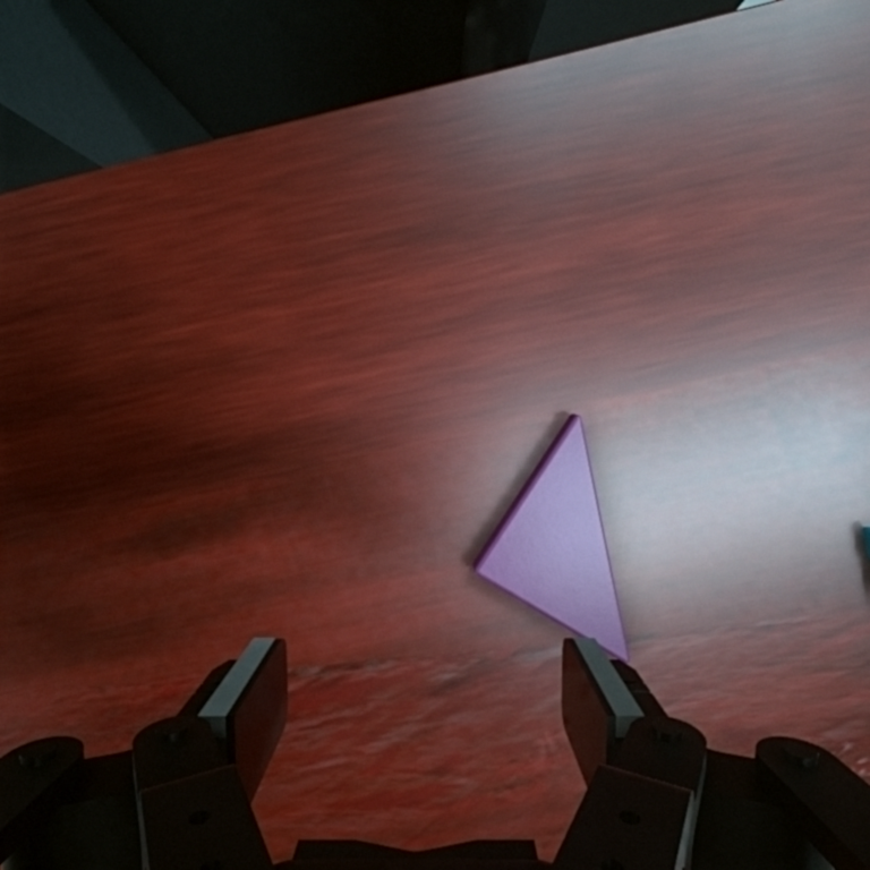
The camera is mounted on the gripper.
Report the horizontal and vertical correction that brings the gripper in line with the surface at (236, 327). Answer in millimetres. Left: 69mm, up: 89mm.
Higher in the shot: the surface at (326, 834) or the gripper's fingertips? The gripper's fingertips.
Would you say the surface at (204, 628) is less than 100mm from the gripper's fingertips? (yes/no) No.
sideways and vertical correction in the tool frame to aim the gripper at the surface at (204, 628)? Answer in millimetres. Left: 84mm, down: 23mm.
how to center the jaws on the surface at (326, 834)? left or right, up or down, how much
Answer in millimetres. Left: 40mm, down: 106mm.
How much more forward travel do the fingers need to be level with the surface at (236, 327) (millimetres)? 84mm.
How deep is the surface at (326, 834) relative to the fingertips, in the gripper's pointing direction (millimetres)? 87mm.
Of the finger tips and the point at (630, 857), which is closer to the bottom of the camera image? The point at (630, 857).
